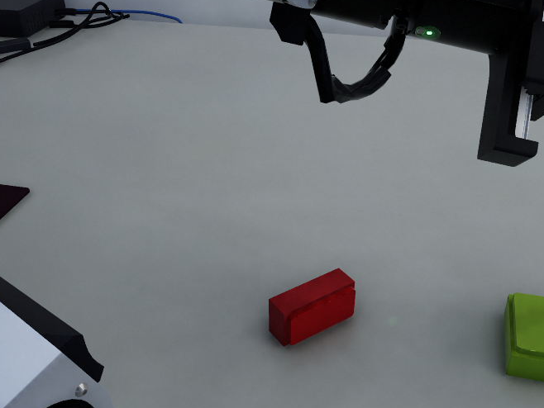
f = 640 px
Which has the larger distance to the camera, the spot at pixel (269, 62) or the lime green toy brick at (531, 340)? -> The spot at pixel (269, 62).
How long would a straight line from the red toy brick at (292, 313) to the lime green toy brick at (531, 340) be? In cm, please. -> ~16.0 cm.
What is the direct line distance between the spot at pixel (265, 173) and the spot at pixel (326, 336)? In cm, please. -> ~24.7 cm.
how far apart the spot at pixel (308, 277) and the spot at pixel (143, 215)
In cm, please. -> ~18.1 cm.
